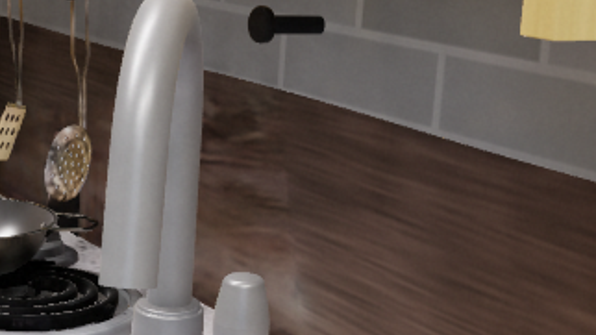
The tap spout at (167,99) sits 15.2 inches from the camera.
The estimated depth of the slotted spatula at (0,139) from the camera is 31.8 inches.
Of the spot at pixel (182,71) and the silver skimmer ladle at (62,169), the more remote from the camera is the silver skimmer ladle at (62,169).
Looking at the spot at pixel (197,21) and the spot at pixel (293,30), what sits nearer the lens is the spot at pixel (197,21).
